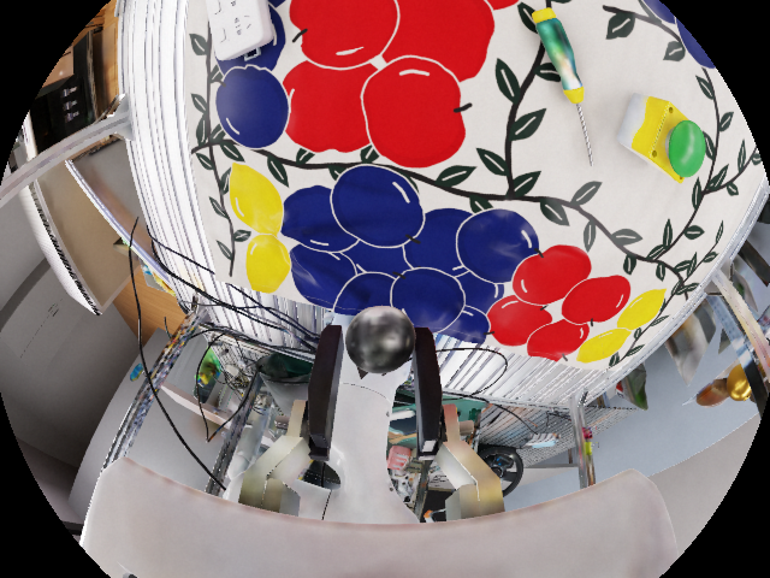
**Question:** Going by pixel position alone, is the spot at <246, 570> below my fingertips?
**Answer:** Yes.

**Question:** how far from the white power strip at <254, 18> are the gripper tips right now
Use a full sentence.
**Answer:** The distance from the fingertips to the white power strip at <254, 18> is 33.8 centimeters.

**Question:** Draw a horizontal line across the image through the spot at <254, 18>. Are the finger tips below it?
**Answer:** Yes.

